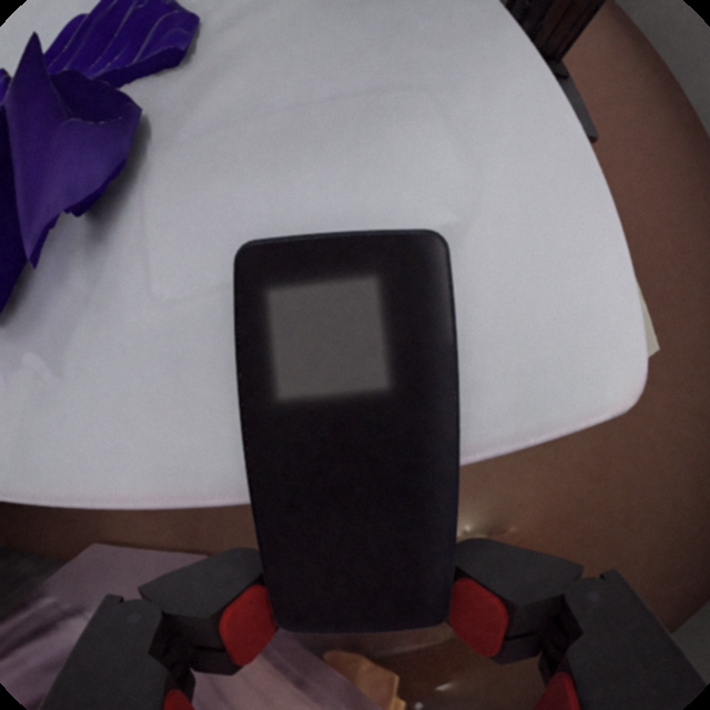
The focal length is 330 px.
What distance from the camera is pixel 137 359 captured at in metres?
0.144

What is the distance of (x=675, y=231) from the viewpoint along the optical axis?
0.897 m

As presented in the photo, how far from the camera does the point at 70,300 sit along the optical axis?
143mm

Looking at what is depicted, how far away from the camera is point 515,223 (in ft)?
0.469

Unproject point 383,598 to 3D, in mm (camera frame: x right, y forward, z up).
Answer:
(11, 103, -93)

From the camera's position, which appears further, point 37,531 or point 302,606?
point 37,531

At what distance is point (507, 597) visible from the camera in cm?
8.5

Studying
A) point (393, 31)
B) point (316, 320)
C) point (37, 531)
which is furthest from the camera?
point (37, 531)

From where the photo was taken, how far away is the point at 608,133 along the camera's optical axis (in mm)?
886

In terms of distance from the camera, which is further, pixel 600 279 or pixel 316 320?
pixel 600 279

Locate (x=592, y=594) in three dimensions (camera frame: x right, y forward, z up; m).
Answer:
(0.080, 0.071, -0.081)

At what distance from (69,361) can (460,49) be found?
0.305 meters

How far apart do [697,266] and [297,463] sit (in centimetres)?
182.0

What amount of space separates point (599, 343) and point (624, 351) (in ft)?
0.069

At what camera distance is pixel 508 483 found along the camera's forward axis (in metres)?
0.916

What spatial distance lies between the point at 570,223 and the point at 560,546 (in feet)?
4.188

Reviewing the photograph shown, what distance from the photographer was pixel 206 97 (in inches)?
5.53
